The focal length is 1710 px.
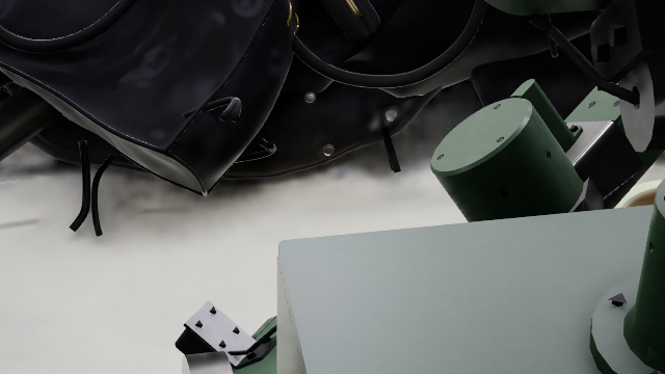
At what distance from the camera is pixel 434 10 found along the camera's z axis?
129.4 cm

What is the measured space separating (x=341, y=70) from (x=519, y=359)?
72.0 cm

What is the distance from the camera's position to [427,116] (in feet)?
4.75

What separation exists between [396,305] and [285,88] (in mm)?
738

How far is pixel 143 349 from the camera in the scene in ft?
4.01

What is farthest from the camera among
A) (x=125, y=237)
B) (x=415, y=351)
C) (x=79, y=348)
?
(x=125, y=237)

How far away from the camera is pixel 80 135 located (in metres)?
1.35

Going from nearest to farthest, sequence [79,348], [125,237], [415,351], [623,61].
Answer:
[623,61]
[415,351]
[79,348]
[125,237]

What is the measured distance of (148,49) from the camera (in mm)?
1303

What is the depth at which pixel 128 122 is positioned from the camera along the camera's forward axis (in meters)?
1.27

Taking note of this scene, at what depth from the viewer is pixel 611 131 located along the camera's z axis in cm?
77.6

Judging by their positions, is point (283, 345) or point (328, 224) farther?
point (328, 224)

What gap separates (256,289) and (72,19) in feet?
0.84

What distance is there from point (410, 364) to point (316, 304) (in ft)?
0.15

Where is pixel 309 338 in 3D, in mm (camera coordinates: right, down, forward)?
(-8, 54, 606)

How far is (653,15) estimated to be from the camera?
1.705 ft

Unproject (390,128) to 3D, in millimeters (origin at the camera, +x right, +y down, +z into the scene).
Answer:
(47, -48, 1390)

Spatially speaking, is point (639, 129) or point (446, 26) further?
point (446, 26)

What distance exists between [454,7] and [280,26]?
133mm

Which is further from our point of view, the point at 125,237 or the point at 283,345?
the point at 125,237

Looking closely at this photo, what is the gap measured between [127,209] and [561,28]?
369mm

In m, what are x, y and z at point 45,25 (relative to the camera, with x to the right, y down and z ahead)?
(-0.222, -0.125, 1.322)

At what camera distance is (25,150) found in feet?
4.59
